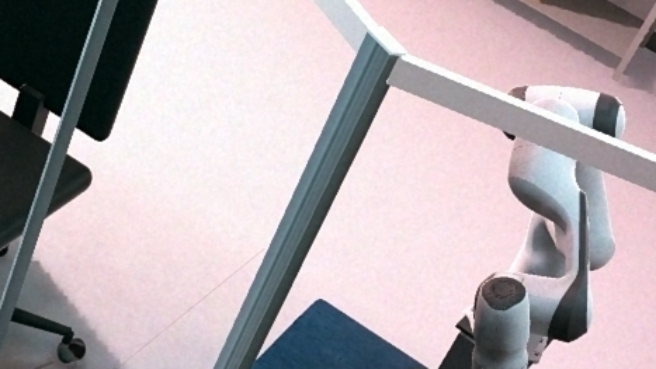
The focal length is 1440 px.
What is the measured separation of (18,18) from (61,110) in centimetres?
22.9

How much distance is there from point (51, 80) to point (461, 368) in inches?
44.79

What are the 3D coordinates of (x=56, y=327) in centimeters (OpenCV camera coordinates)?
(-65.5, 34.7, 345.2)

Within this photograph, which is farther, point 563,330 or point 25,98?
point 25,98

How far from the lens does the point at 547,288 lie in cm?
232.2

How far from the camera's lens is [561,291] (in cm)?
231.5

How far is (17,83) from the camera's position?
131.01 inches

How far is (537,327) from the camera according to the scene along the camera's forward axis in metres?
2.325

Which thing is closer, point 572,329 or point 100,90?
point 572,329

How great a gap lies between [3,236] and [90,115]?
15.41 inches

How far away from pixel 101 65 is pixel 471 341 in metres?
1.021

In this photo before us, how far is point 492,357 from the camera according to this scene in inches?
89.75

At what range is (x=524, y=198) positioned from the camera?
2425mm

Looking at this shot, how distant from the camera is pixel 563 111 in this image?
2.452 metres

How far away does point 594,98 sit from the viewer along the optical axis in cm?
253.3

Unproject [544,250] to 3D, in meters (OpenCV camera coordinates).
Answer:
(0.430, 0.131, 2.879)

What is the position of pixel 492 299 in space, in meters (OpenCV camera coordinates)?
(0.255, 0.179, 2.248)

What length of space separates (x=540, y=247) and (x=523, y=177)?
498 mm

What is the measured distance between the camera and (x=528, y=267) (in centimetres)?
287.3

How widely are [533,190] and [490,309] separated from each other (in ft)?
0.849
